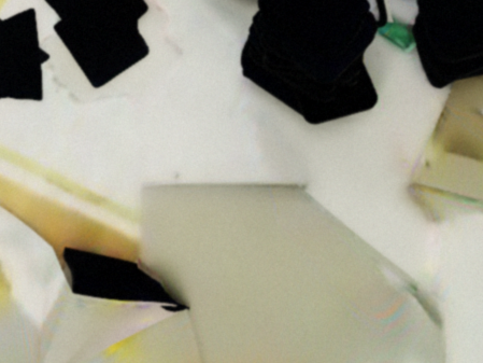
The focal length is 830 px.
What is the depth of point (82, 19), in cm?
136.7
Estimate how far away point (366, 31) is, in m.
1.23
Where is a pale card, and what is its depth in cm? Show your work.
Pixel: (244, 274)
Endpoints: (197, 345), (391, 260)
Size in the image = √((391 − 197)² + (345 − 260)²) = 212 px
Physical size ≈ 32.3 cm
Distance = focal length × physical size ÷ size in the image = 830 × 32.3 ÷ 212 = 126.5 cm
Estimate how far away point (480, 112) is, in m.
1.34
